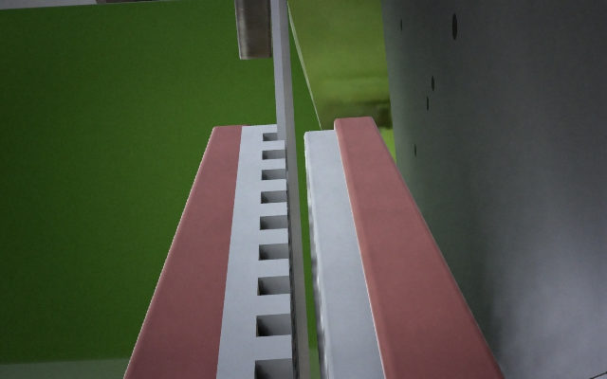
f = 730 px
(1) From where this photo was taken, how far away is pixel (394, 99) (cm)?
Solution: Approximately 32.5 centimeters.
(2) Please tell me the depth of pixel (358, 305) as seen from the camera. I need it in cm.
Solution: That's 4.5 centimeters.
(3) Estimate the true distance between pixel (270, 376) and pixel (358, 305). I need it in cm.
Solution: approx 0.8 centimeters
